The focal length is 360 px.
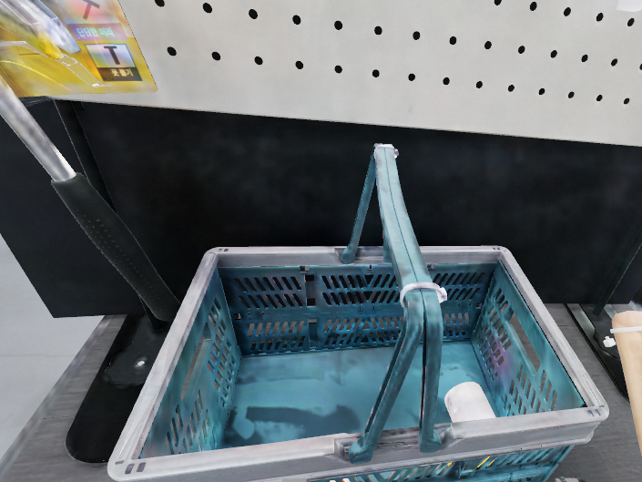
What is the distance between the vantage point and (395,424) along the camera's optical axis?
13.90 inches

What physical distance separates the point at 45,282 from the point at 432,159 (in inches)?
17.42

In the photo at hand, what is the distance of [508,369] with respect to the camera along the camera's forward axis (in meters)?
0.322

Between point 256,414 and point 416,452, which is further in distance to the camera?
point 256,414

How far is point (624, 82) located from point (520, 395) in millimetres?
303

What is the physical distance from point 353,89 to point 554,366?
276mm

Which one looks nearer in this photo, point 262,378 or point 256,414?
point 256,414

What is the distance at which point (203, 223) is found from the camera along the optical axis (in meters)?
0.434

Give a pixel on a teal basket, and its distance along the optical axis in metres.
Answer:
(315,394), 0.392 metres

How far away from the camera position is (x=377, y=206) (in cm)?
40.6

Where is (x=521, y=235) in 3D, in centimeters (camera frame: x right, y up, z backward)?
(25.7, 0.6, -40.7)

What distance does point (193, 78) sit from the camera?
0.309 m

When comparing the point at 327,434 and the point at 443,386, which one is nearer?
the point at 327,434

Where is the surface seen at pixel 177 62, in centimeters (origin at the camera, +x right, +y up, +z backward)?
(-9.4, 12.7, -30.4)

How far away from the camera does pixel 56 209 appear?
0.433 m

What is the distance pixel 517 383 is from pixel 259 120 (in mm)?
350

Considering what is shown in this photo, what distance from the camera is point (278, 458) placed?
0.203m

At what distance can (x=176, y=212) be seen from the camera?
0.428 m
